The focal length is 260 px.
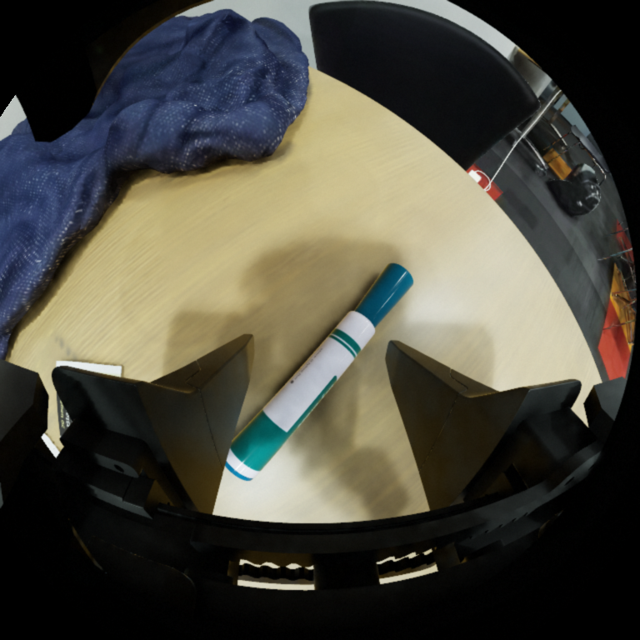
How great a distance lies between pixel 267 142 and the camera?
14.0cm

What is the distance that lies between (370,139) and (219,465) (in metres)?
0.23

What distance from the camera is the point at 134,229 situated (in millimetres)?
140

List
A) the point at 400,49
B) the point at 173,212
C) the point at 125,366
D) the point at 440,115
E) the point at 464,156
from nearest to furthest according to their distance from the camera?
the point at 125,366, the point at 173,212, the point at 400,49, the point at 440,115, the point at 464,156

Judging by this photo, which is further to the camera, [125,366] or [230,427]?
[125,366]

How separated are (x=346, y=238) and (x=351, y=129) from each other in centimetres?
11.5

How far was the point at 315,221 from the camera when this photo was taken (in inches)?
5.96

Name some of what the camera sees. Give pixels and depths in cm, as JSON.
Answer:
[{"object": "marker", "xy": [342, 342], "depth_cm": 11.8}]

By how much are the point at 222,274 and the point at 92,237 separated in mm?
120

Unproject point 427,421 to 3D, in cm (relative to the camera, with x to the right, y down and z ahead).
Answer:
(3.6, 3.4, 7.7)

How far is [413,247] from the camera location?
0.505 feet

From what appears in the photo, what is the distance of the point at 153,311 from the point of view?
0.13m

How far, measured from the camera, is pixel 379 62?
0.35 m

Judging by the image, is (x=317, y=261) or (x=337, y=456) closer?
(x=337, y=456)

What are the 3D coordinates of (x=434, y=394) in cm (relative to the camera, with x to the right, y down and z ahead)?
(3.6, 2.3, 7.5)

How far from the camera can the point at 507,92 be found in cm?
26.1

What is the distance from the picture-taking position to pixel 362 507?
11.6 centimetres

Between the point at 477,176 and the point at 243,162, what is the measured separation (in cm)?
152.4
